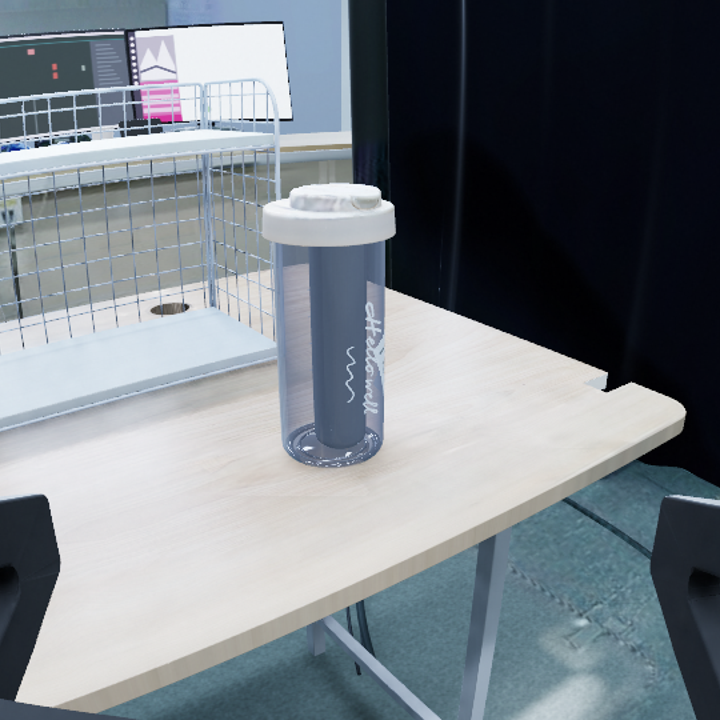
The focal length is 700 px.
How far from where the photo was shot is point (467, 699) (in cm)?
78.2

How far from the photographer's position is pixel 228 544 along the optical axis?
0.384 meters

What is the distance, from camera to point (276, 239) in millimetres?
406

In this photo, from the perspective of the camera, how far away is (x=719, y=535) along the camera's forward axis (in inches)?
3.29

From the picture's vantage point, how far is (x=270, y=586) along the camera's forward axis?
351 millimetres

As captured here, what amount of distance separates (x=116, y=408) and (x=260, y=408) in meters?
0.120

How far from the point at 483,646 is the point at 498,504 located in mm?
396

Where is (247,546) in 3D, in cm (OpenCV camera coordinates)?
(-6.4, 10.5, 38.3)

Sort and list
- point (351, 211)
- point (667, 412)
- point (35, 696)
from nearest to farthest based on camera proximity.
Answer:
point (35, 696) → point (351, 211) → point (667, 412)

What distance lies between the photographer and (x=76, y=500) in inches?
16.58

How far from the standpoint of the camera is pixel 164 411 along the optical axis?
1.785ft

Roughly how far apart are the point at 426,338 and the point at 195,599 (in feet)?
1.364

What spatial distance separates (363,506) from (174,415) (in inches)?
7.62

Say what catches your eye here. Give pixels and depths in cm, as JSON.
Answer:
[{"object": "lidded bottle", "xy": [327, 324], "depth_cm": 41.9}]

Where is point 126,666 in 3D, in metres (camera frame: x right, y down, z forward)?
(-0.110, 0.142, 0.292)

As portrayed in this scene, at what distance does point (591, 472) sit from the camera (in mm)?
462

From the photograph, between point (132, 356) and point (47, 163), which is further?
point (132, 356)
